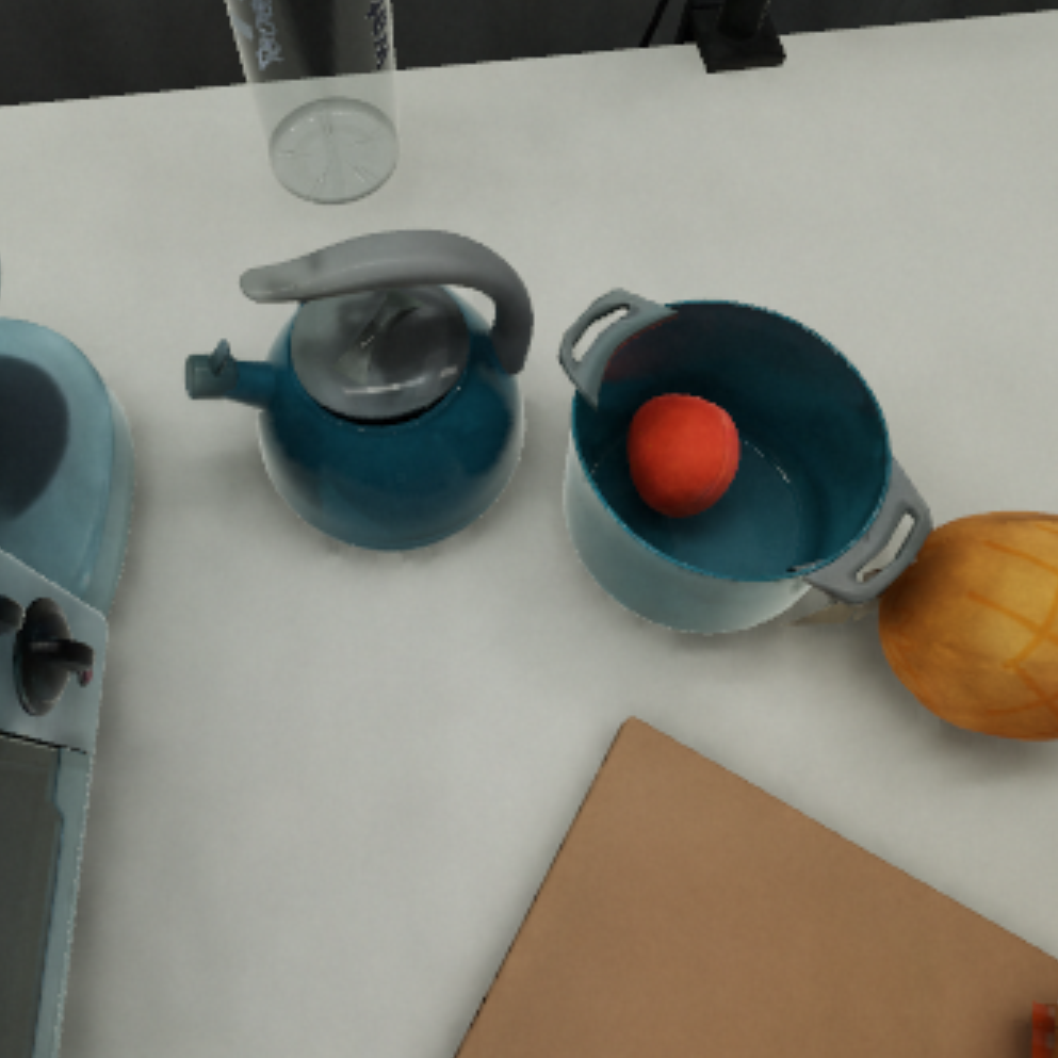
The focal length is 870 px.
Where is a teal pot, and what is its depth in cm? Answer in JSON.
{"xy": [832, 455], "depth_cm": 35.9}
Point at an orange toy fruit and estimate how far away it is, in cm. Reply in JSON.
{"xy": [1002, 608], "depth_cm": 29.8}
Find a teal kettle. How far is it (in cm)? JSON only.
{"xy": [381, 461], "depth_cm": 34.2}
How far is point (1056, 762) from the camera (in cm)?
35.1
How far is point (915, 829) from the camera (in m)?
0.34
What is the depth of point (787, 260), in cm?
44.6
